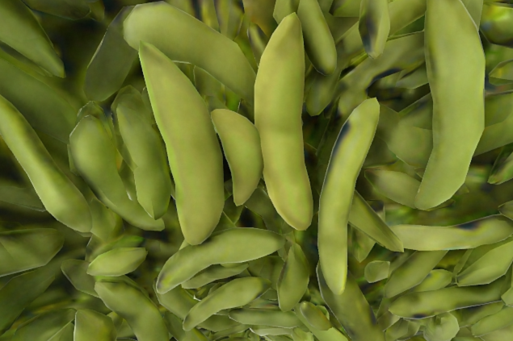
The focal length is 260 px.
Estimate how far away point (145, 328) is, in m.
0.105
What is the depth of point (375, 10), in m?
0.060
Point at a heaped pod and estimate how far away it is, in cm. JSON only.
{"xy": [460, 298], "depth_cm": 8.0}
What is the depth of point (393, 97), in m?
0.087
